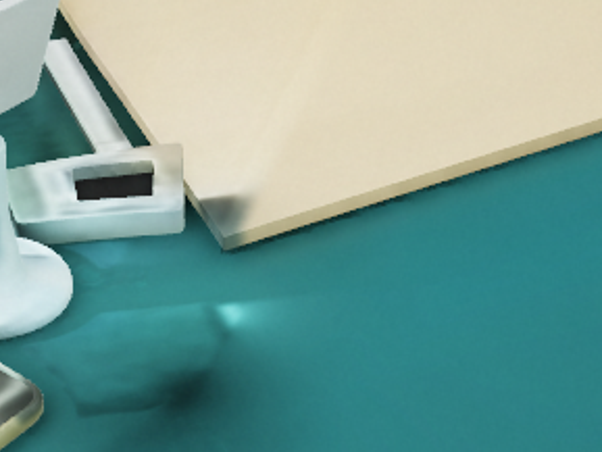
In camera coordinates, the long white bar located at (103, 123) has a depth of 1.29 metres.
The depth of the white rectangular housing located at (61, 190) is 1.24 metres.
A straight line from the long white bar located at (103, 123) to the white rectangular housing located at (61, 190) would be 0.06 metres long.
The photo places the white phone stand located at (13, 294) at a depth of 1.19 metres.
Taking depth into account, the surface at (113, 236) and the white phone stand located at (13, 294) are 0.07 metres apart.
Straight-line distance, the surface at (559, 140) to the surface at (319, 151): 0.11 metres.
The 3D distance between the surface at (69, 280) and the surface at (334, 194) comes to 0.13 metres.
